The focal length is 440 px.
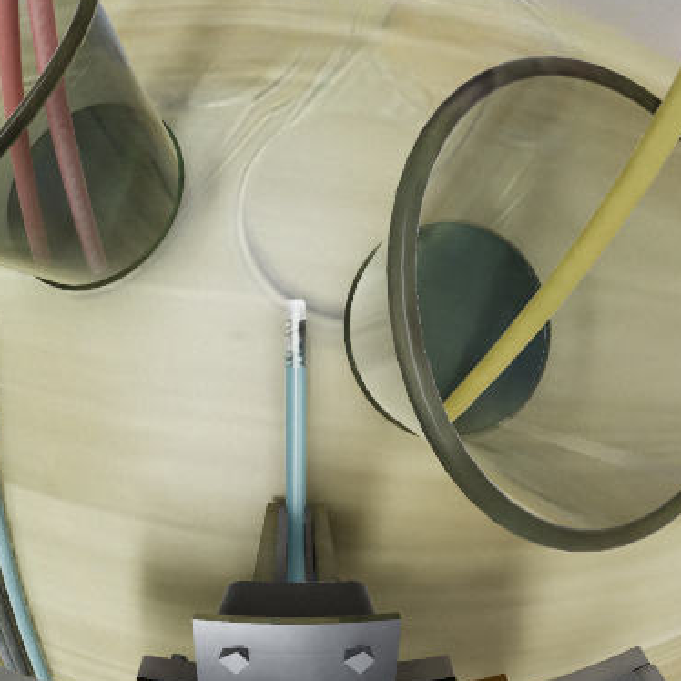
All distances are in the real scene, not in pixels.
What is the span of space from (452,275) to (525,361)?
0.146 feet

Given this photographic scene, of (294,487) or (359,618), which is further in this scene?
(294,487)

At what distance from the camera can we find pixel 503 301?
0.161 meters

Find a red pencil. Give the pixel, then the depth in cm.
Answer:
(39, 20), 6.8 cm

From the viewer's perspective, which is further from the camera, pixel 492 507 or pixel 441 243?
pixel 441 243

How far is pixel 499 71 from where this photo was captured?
6.2 cm

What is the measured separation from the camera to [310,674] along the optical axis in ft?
0.154

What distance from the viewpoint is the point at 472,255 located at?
16.1cm

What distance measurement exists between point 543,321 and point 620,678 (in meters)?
0.088

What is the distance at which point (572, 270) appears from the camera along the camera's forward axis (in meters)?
0.093

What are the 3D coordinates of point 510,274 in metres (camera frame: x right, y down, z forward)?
(0.068, -0.025, 0.162)

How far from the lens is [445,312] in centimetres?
15.9

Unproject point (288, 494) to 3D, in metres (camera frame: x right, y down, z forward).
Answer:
(-0.017, 0.054, 0.144)

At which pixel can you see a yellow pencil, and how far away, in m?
(561, 279), 0.096 m

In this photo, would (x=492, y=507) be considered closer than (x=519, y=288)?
Yes

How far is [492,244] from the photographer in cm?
16.2

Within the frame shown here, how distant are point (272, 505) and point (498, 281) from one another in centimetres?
11.7

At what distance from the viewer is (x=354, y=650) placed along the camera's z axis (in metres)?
0.047

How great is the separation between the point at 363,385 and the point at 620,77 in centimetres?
12.2
